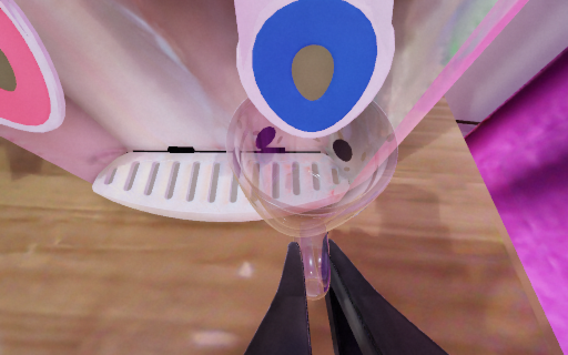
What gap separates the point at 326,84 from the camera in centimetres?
7.0

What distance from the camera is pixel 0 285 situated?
15.8 cm

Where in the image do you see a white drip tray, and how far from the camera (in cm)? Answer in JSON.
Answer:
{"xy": [152, 184], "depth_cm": 18.2}

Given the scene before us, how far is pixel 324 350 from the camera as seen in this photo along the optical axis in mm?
146

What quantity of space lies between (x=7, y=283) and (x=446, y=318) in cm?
32.8

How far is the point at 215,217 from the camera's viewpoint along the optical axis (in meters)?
0.175

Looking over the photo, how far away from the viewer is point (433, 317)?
0.156 meters

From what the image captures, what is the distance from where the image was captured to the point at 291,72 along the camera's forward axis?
0.068 metres

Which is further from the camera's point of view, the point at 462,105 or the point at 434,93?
the point at 462,105

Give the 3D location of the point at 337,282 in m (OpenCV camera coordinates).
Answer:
(0.018, 0.034, 0.070)

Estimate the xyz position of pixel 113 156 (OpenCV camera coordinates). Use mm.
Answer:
(-144, -17, 180)

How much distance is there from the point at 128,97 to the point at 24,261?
16.0cm

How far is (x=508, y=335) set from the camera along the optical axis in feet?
0.501

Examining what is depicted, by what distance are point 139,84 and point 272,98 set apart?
105mm

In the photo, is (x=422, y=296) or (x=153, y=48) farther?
(x=422, y=296)

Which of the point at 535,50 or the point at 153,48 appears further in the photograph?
the point at 535,50

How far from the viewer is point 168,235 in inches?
7.07

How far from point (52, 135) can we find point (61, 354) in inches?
5.67
